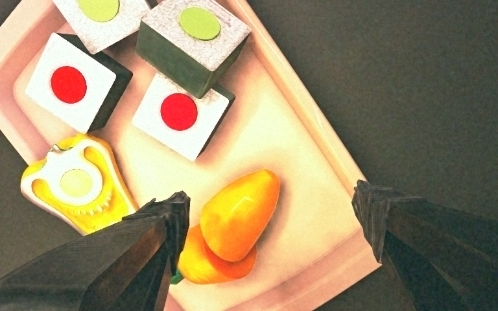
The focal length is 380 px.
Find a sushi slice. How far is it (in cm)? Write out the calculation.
Pixel: (196, 30)
Edge pixels: (151, 10), (229, 67)
Size in the image = √((229 - 151)² + (67 - 10)²) = 97 px
Actual size ≈ 4.2 cm
Distance from the camera = focal length × actual size / size in the image = 380 × 4.2 / 97 = 16.5 cm
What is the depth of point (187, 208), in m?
0.137
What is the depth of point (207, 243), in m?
0.184
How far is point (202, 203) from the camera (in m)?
0.214
